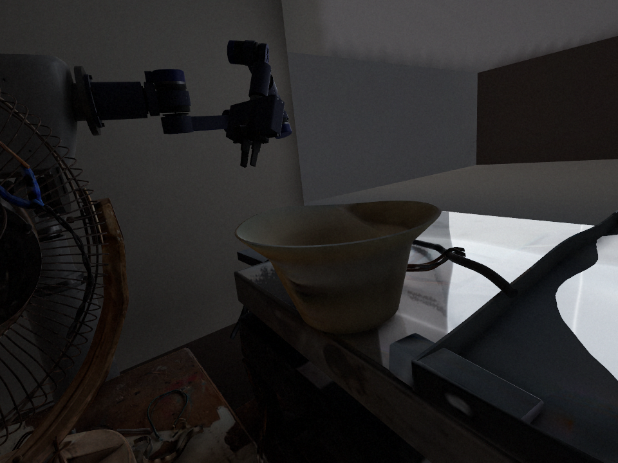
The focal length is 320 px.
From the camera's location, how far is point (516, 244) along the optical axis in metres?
0.381

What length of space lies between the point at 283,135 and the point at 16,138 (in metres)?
0.740

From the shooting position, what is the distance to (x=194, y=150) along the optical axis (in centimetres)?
193.4

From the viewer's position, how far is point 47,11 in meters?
1.456

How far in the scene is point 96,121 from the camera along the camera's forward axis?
2.637ft

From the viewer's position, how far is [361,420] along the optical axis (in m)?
0.247

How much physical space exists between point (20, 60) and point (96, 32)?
3.884 feet

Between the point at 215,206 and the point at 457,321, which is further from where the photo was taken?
the point at 215,206

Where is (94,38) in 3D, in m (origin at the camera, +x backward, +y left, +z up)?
(-1.573, 1.070, 0.959)

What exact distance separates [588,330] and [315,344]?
18.1 cm

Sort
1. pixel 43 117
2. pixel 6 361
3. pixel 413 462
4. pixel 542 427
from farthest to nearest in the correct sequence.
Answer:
pixel 6 361 → pixel 43 117 → pixel 413 462 → pixel 542 427

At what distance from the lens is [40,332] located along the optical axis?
0.835 meters

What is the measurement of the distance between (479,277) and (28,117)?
939 mm

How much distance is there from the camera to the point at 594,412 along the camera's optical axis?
14.5 centimetres

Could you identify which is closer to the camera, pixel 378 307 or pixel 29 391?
pixel 378 307

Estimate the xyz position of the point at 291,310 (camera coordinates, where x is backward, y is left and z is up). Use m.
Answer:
(-0.277, 0.016, -0.069)

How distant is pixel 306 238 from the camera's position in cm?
29.9
